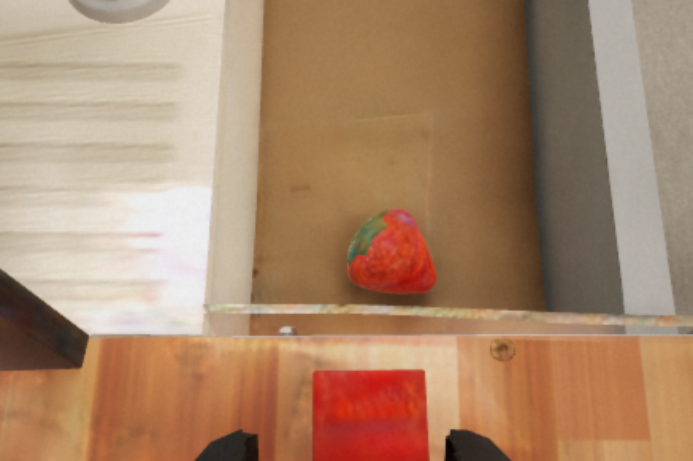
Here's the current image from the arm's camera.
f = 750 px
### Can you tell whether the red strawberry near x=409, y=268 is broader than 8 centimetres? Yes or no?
No.

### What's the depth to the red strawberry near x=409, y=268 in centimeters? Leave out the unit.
34.5

